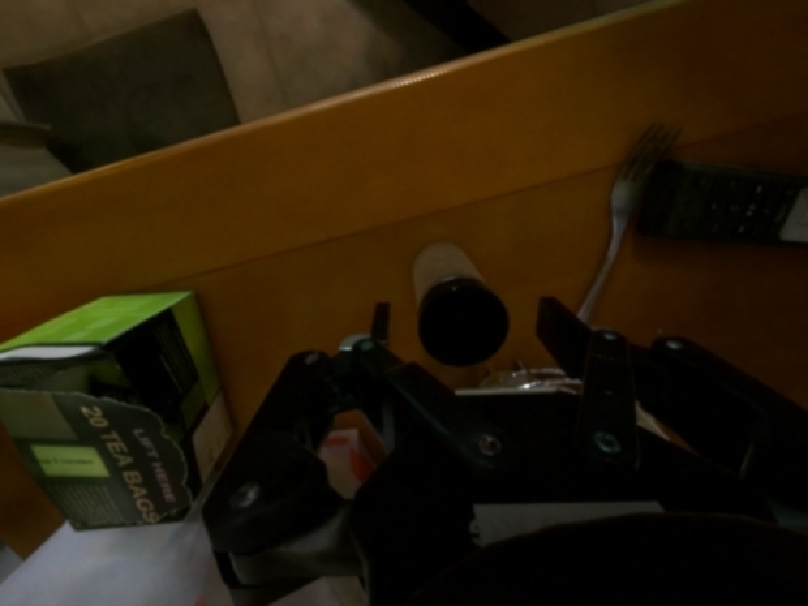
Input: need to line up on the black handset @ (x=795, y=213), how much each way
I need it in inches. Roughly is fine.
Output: Right 9 inches and up 2 inches
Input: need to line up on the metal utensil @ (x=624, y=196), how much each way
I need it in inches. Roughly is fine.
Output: Right 5 inches and up 2 inches
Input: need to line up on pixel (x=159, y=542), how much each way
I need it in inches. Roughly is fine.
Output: Left 8 inches and down 7 inches
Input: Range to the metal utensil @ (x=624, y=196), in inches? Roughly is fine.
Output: 9 inches
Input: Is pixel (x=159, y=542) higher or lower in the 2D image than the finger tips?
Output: Lower
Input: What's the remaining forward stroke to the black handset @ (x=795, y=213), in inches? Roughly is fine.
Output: 2 inches
